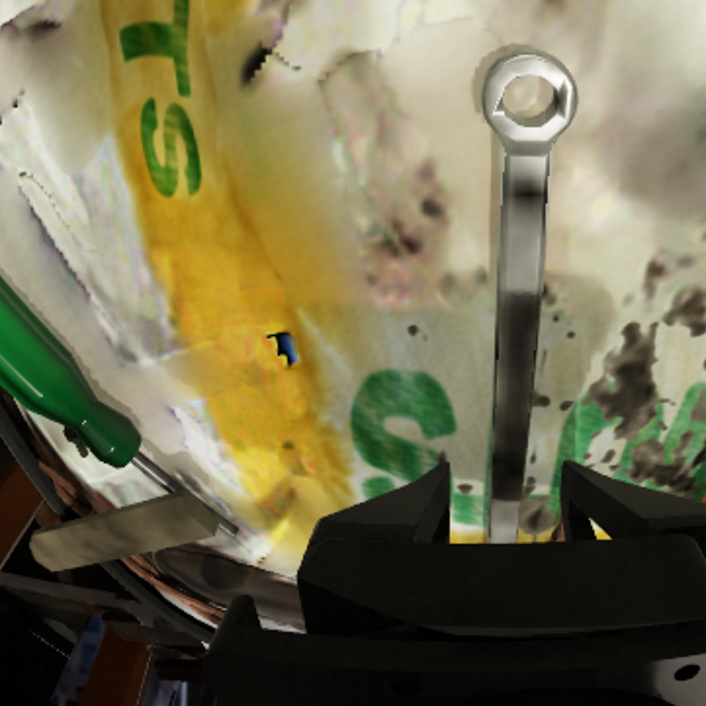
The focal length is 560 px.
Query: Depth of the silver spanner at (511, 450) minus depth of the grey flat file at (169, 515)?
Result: Approximately -2.7 cm.
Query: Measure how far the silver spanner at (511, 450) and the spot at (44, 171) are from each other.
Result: It comes to 14.7 cm.
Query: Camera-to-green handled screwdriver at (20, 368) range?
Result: Approximately 14.8 cm.
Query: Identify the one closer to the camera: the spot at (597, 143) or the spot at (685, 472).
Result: The spot at (597, 143).
